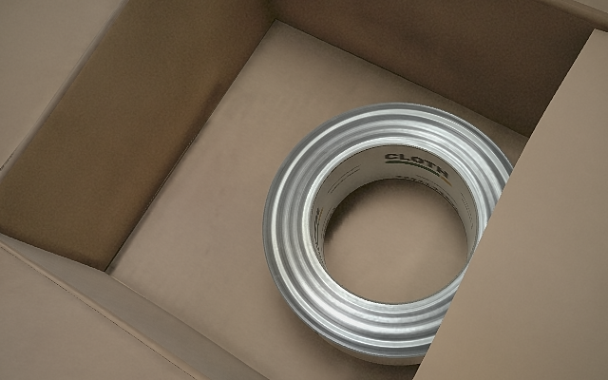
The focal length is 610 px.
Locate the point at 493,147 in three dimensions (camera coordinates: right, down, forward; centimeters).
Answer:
(9.8, -2.2, 31.8)

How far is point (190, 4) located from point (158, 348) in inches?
7.73

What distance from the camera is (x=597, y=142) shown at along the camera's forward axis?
0.24 metres

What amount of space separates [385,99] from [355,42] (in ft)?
0.13

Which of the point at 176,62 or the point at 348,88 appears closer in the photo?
the point at 176,62

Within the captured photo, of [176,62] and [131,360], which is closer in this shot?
[131,360]

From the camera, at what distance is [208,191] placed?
393 millimetres

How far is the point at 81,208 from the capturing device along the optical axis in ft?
1.11

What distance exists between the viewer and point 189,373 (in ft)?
0.75

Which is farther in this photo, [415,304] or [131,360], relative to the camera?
[415,304]

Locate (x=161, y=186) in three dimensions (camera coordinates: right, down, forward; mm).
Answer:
(-92, -2, 399)

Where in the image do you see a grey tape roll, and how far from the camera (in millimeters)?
(370,140), 330 millimeters

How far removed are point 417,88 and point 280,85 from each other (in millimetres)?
90

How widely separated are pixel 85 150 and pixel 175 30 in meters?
0.08

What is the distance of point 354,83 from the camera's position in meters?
0.40

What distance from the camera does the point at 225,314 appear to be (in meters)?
0.36

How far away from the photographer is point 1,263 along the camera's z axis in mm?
252

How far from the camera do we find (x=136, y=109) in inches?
13.42
